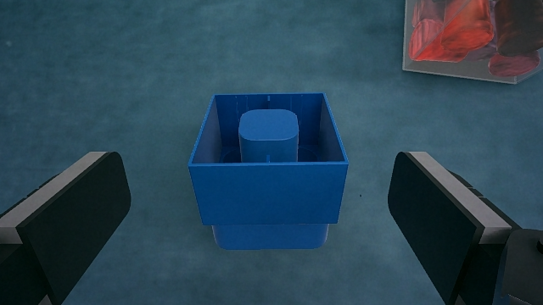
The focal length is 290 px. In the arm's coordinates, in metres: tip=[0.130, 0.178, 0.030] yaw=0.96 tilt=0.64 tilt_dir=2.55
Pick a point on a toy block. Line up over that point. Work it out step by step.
Toy block: at (277, 189)
Spot straight below the gripper: (261, 175)
Gap right in the image ≈ 0.006 m
Gap up in the image ≈ -0.005 m
Image right, in the arm's axes = (cos(yaw), sin(yaw)) = (cos(0.96), sin(0.96)) = (0.574, 0.819)
Image up, in the arm's axes = (-sin(yaw), cos(yaw)) = (-0.819, 0.574)
Move = gap right * image right + gap up * image up = 0.006 * (0.574, 0.819) + (-0.005) * (-0.819, 0.574) = (0.008, 0.002) m
New position = tip + move = (0.130, 0.178) + (0.008, 0.002) = (0.138, 0.180) m
Length of the move = sqrt(0.008^2 + 0.002^2) = 0.008 m
Already lined up (within 0.02 m)? 0.008 < 0.02, so yes
